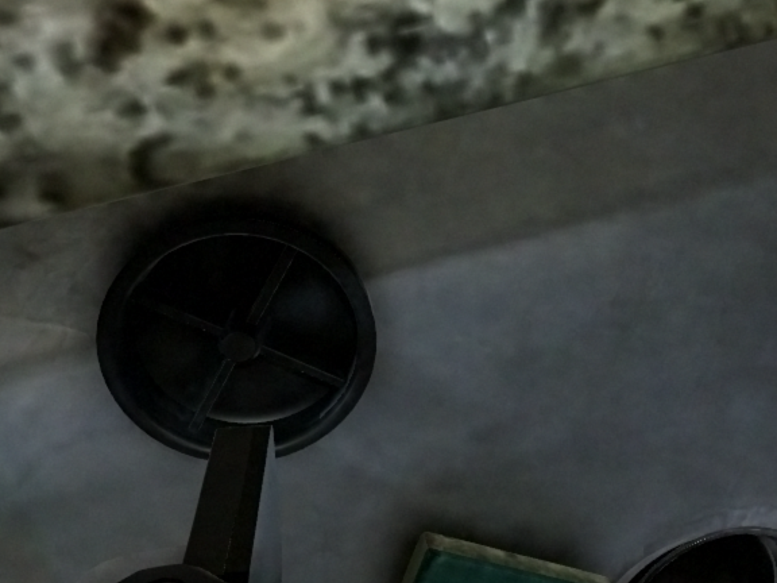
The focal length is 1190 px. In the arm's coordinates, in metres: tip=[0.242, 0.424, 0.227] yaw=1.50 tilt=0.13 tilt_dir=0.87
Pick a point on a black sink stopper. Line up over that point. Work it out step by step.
Black sink stopper: at (171, 328)
Spot straight below the gripper: (384, 107)
Gap right in the image: about -0.070 m
Gap up in the image: about -0.063 m
Image right, in the arm's axes = (cos(yaw), sin(yaw)) = (cos(1.50), sin(1.50)) = (0.071, 0.997)
Image up, in the arm's axes = (-sin(yaw), cos(yaw)) = (-0.997, 0.071)
Move = gap right * image right + gap up * image up = -0.070 * (0.071, 0.997) + (-0.063) * (-0.997, 0.071) = (0.058, -0.074) m
New position = tip + move = (0.242, 0.424) + (0.058, -0.074) = (0.300, 0.350) m
Distance to move = sqrt(0.058^2 + (-0.074)^2) = 0.094 m
Lined up already (within 0.02 m)? 0.094 >= 0.02, so no
